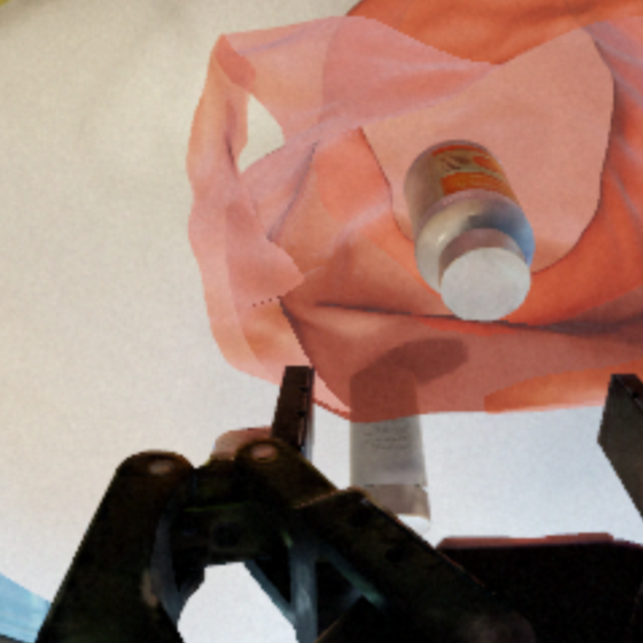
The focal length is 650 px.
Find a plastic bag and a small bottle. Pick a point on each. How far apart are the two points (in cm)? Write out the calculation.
Plastic bag: at (520, 25), depth ≈ 18.7 cm
Small bottle: at (458, 178), depth ≈ 28.5 cm
Gap in the image plane ≈ 2.8 cm
Depth gap = 28.5 - 18.7 = 9.8 cm
Straight-line distance = sqrt(gap in the image plane^2 + depth gap^2) = sqrt(2.8^2 + 9.8^2) = 10.2 cm
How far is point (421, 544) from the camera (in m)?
0.09
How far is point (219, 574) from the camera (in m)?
0.62
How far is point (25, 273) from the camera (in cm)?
38.2
